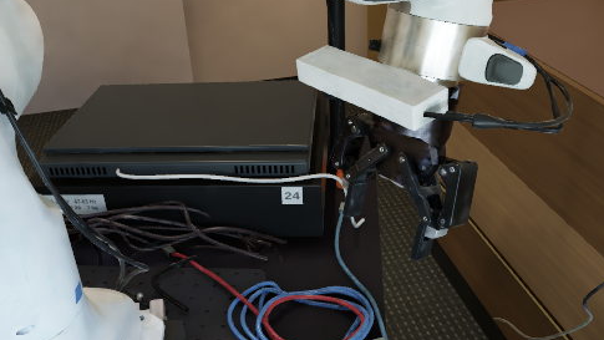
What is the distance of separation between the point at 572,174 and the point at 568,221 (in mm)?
97

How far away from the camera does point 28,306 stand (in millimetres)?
436

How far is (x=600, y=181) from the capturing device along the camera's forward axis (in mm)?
1128

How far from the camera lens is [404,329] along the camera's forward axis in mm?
1741

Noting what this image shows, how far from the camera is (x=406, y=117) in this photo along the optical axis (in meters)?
0.456

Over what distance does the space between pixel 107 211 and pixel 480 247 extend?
1.086 m

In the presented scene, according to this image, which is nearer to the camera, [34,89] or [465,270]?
[34,89]

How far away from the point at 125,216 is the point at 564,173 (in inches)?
33.34

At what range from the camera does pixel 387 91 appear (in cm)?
46.6

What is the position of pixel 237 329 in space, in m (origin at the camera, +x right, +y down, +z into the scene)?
(-0.078, 0.193, 0.745)

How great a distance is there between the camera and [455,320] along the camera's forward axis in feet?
5.789

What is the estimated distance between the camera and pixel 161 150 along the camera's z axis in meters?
0.894

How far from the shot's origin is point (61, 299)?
1.510ft

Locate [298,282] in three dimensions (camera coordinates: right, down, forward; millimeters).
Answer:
(-5, 152, 838)

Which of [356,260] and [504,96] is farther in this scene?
[504,96]

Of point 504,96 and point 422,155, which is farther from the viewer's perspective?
point 504,96

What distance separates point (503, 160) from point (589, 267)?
0.350m
